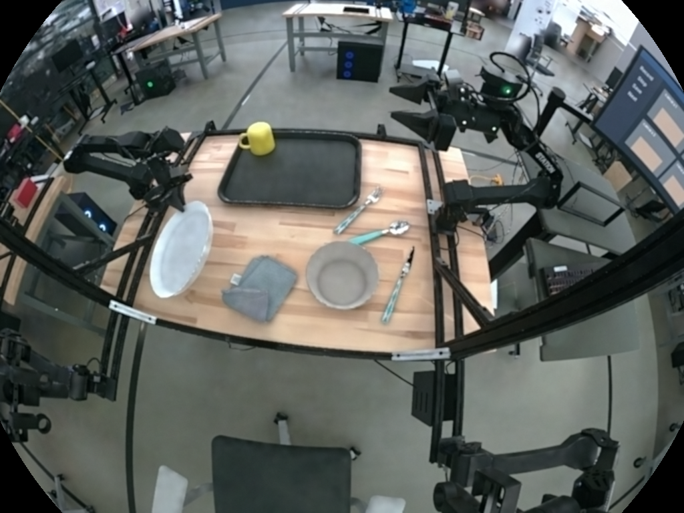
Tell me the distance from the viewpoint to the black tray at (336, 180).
~79.5 cm
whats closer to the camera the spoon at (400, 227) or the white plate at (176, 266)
The white plate
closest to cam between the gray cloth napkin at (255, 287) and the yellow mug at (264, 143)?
The gray cloth napkin
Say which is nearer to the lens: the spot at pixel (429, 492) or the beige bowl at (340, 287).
The beige bowl at (340, 287)
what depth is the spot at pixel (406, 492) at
~100.1 cm
